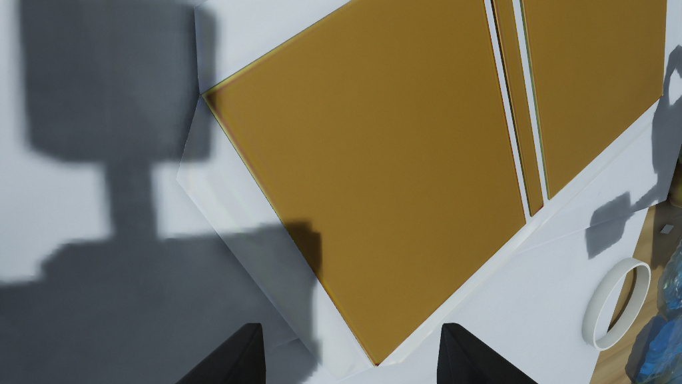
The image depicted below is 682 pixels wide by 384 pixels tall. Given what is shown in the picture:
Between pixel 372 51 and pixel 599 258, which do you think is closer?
pixel 372 51

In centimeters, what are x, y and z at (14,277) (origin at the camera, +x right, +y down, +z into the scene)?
(-9.0, 2.3, 11.9)

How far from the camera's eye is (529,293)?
280mm

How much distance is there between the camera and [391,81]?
6.32 inches

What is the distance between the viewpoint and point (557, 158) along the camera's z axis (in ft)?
0.784

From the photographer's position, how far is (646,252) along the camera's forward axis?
37.4 centimetres

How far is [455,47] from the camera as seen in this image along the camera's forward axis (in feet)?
0.566

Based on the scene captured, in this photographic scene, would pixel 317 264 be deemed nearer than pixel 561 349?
Yes

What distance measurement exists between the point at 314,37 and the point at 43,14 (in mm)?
72

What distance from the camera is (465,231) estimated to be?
21.5 cm

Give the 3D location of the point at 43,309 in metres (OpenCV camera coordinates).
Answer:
(-0.087, 0.034, 0.125)

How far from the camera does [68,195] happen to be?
0.119m

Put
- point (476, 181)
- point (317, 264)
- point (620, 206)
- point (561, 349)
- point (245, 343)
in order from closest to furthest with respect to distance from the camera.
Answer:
point (245, 343) < point (317, 264) < point (476, 181) < point (620, 206) < point (561, 349)

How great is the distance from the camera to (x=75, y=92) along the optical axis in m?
0.113

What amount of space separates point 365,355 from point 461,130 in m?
0.115

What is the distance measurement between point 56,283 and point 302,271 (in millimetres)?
81

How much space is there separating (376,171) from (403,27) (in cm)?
5.4
